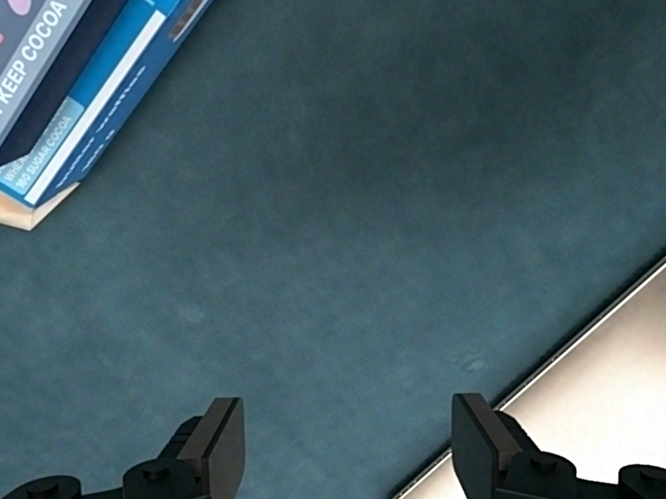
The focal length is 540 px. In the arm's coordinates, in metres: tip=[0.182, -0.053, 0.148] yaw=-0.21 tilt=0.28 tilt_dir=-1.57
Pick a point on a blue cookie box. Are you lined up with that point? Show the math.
Blue cookie box: at (61, 149)
Where the gripper would land: (324, 230)
Error right in the image ~ -0.104 m
Error up in the image ~ 0.058 m
Image right, in the arm's axes = (cos(yaw), sin(yaw)) = (cos(-0.21), sin(-0.21)) = (0.978, -0.208)
Image up, in the arm's axes = (-sin(yaw), cos(yaw)) = (0.208, 0.978)
Move = error right * image right + error up * image up = -0.104 * (0.978, -0.208) + 0.058 * (0.208, 0.978) = (-0.090, 0.078) m
Goal = tip + move = (0.182, -0.053) + (-0.090, 0.078) = (0.092, 0.025) m
Length of the move = sqrt((-0.090)**2 + 0.078**2) = 0.119 m
Lined up (within 0.02 m)? 0.119 >= 0.02, so no
